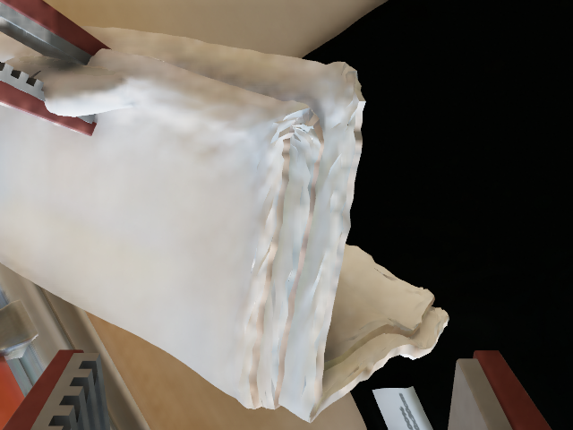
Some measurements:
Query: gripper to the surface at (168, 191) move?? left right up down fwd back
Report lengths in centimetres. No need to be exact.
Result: The fingertips need to go 3 cm left, 1 cm up and 6 cm forward.
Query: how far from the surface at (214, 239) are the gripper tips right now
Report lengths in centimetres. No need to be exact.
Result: 6 cm in a straight line.
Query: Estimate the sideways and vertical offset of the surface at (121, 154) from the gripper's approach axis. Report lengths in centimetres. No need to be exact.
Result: To line the gripper up with the surface at (121, 154) in its own frame, it should move 4 cm left and 2 cm up.
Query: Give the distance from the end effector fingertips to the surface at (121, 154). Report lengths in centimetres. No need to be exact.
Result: It's 9 cm.
